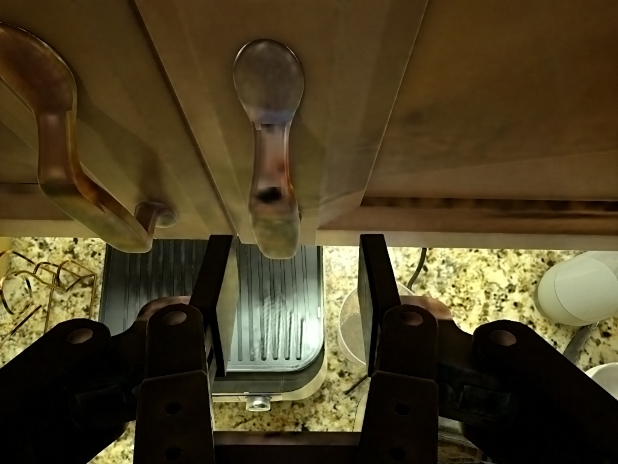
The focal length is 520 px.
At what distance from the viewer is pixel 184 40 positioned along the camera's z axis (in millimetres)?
105

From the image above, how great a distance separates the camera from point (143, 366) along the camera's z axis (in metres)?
0.109

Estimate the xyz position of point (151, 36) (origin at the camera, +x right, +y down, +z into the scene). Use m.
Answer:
(-0.032, -0.040, 0.107)

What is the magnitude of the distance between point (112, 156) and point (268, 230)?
0.057 metres

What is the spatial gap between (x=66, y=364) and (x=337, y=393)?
65.7 centimetres

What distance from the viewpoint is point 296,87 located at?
114mm

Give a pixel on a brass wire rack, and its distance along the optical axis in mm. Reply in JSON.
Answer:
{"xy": [22, 312], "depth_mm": 645}

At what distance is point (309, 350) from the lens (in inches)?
25.54

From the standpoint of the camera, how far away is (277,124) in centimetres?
12.3

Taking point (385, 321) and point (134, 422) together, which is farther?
point (134, 422)

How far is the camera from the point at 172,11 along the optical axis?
9.7cm

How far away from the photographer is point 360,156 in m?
0.166

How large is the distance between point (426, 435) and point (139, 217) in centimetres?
14.5

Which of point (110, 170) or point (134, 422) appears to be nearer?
point (110, 170)

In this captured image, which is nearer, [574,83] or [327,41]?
[327,41]

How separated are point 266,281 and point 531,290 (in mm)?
394

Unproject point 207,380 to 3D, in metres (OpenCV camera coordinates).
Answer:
(-0.018, 0.026, 0.092)

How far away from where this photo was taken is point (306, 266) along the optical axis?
26.80 inches
